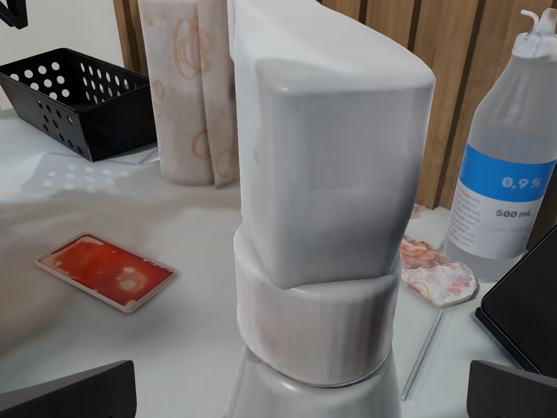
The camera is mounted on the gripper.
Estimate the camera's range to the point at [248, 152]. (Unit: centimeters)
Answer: 6.8 cm.
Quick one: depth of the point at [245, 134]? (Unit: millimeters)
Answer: 68 mm.
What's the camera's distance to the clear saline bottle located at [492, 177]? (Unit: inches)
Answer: 13.9 in.
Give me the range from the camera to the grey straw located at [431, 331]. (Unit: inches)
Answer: 13.7 in.
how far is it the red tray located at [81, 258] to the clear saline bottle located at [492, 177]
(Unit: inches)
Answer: 14.5 in.
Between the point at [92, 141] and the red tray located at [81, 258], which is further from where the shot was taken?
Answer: The point at [92, 141].
